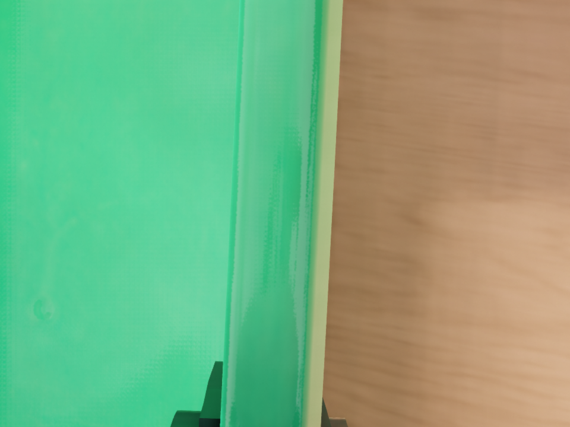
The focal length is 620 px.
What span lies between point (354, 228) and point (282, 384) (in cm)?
16.0

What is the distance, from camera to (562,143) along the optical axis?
8.75 inches

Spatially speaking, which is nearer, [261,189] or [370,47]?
[261,189]

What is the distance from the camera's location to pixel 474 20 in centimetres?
23.1

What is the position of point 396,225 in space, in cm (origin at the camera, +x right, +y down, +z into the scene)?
(4.4, 0.5, 24.2)

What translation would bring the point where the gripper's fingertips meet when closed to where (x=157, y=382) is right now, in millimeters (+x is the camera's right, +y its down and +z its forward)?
(-45, 14, 90)

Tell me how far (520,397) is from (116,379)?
0.514 feet

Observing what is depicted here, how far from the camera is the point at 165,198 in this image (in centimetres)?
23.8

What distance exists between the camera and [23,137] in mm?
260

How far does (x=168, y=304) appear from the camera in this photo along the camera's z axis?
23.9 centimetres

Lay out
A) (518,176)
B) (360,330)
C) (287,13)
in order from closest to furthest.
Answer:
(287,13)
(518,176)
(360,330)

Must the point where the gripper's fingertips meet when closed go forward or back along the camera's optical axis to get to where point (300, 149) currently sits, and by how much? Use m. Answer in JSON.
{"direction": "back", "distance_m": 0.060}

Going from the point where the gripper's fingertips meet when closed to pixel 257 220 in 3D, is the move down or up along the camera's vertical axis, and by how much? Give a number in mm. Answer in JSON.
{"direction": "up", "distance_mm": 51}

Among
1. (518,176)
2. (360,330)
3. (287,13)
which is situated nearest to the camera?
(287,13)

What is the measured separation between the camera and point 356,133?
0.809 ft

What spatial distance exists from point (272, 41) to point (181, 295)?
0.16m

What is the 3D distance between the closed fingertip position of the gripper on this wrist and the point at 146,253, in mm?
110

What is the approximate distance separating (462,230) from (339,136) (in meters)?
0.06

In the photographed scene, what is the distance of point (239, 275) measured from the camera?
0.09 m

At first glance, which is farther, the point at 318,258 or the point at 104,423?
the point at 104,423

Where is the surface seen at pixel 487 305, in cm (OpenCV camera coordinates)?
(7.7, 3.5, 23.2)

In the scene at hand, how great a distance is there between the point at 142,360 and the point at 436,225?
12.6cm

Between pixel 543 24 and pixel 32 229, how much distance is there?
216 millimetres

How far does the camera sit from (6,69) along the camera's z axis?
262 mm

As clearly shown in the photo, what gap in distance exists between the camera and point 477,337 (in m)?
0.23

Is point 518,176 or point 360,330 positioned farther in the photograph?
point 360,330

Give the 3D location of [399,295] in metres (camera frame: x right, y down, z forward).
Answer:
(0.045, 0.032, 0.243)
